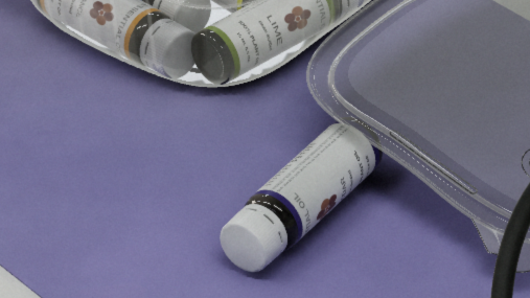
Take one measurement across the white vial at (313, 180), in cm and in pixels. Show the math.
Physical span ~ 2.4 cm
Edge pixels: (293, 158), (336, 205)
Span in the image = sqrt((336 - 293)**2 + (205 - 158)**2) = 64 px
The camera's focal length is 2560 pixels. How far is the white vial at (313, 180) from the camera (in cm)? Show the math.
Depth = focal length * physical span / span in the image = 2560 * 2.4 / 64 = 96.0 cm
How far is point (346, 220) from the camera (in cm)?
97.1
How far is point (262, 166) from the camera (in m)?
1.001
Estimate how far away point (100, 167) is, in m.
1.005
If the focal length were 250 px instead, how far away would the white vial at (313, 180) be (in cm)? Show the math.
Depth = focal length * physical span / span in the image = 250 * 2.4 / 64 = 9.4 cm
